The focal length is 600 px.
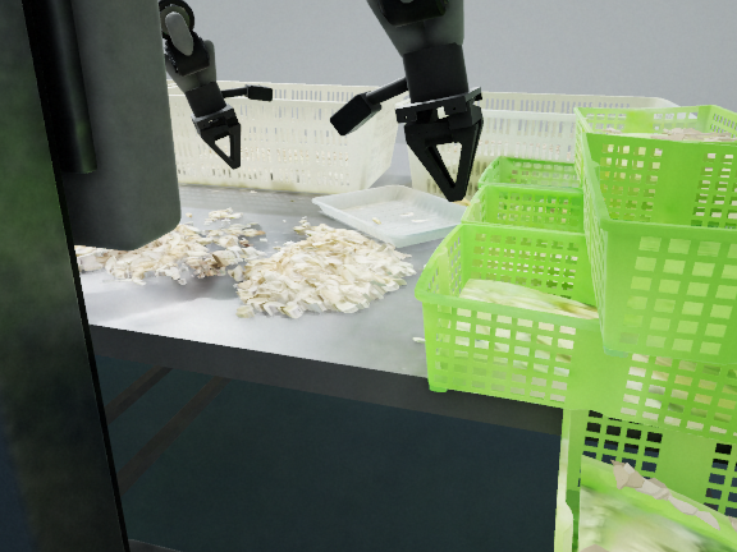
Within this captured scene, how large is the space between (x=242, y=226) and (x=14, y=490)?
0.584 metres

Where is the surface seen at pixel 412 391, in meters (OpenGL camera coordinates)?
(0.044, -0.115, -0.599)

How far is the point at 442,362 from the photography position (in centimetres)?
55.2

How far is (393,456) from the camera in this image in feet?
5.169

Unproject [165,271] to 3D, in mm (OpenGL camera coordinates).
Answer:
(-275, 6, -823)

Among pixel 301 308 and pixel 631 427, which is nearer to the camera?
pixel 631 427

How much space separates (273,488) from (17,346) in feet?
3.588

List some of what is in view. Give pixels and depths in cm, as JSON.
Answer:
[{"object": "white crate", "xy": [550, 138], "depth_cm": 104.7}, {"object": "clear plastic tray", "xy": [374, 203], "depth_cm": 116.0}, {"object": "green basket", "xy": [476, 217], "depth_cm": 79.1}]

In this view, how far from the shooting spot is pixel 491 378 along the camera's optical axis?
0.532 metres

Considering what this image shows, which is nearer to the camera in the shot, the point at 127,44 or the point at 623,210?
the point at 127,44

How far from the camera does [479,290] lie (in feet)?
2.138

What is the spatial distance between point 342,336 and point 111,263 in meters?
0.367

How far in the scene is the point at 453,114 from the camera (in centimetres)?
53.3

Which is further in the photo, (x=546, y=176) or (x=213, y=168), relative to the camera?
(x=213, y=168)

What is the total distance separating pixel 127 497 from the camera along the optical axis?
4.718 ft

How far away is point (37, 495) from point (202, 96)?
2.193ft

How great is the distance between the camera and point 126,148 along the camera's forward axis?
52.1 cm

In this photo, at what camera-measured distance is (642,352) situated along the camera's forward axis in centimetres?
41.4
